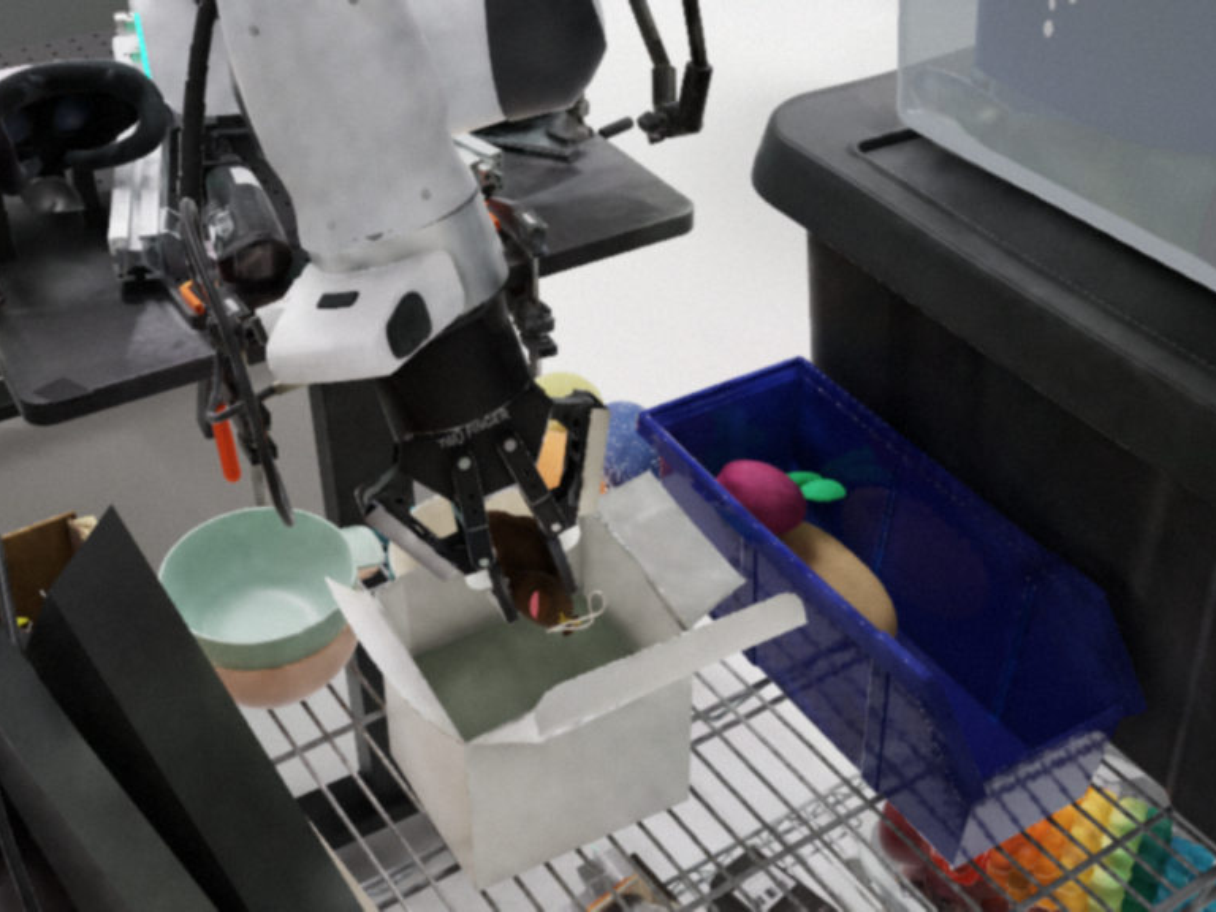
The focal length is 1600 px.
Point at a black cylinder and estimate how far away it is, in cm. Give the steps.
Location: (257, 228)
Endpoints: (204, 219), (270, 205)
Span in pixels = √((270 − 204)² + (219 − 205)²) = 67 px
Physical span ≈ 5.5 cm
Distance = focal length × physical span / span in pixels = 1600 × 5.5 / 67 = 131.3 cm
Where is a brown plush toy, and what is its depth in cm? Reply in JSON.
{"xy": [534, 599], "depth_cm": 82.8}
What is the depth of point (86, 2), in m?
1.81
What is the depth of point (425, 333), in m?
0.72
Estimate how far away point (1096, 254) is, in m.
0.88
